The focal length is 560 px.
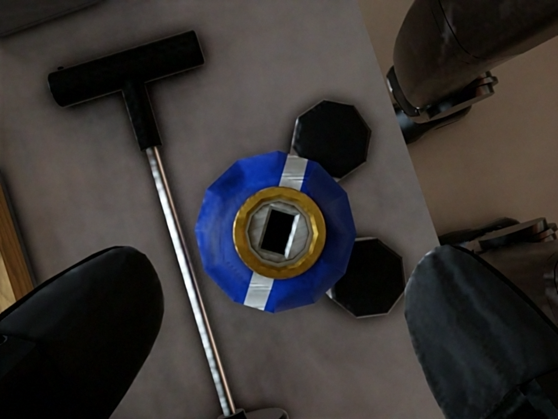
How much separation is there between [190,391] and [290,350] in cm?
4.3

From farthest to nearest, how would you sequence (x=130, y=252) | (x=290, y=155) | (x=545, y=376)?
1. (x=290, y=155)
2. (x=130, y=252)
3. (x=545, y=376)

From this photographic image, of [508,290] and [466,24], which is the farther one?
[466,24]

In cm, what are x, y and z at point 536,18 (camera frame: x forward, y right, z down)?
(34.7, 15.9, -11.8)

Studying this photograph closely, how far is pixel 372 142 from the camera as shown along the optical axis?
0.228m

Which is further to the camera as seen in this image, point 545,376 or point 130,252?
point 130,252

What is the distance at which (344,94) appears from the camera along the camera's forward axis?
0.228 metres

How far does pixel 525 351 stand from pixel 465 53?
36.2 centimetres

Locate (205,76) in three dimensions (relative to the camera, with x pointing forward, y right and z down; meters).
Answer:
(0.227, -0.030, -0.054)

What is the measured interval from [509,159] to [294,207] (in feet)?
3.096

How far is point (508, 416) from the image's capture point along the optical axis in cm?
8.7

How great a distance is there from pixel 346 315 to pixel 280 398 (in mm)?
42

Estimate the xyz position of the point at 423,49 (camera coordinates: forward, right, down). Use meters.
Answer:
(0.455, 0.117, -0.129)

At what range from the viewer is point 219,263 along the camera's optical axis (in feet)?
0.521

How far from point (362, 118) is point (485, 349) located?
0.425ft

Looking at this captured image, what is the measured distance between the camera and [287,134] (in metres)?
0.227

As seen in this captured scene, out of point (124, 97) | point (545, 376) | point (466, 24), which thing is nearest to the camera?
point (545, 376)

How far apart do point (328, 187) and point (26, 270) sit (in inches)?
5.01

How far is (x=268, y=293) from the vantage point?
159 millimetres

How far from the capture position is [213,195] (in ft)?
0.532

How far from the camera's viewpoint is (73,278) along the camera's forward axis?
0.319 ft

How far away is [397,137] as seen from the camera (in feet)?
0.748
